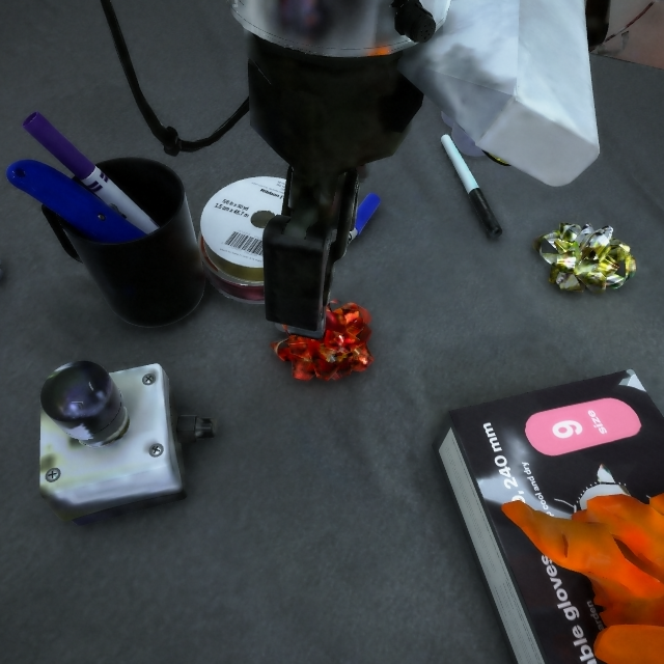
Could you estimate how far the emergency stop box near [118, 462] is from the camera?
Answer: 312 millimeters.
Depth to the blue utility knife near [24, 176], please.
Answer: 339 millimeters.
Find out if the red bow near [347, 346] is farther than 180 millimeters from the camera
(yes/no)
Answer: Yes.
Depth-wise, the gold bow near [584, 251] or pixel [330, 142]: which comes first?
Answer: Pixel [330, 142].
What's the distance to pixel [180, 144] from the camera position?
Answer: 270 millimeters.
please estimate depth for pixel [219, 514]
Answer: 352 millimeters.
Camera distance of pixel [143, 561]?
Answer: 337 millimeters.
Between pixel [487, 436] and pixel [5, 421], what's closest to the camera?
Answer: Pixel [487, 436].
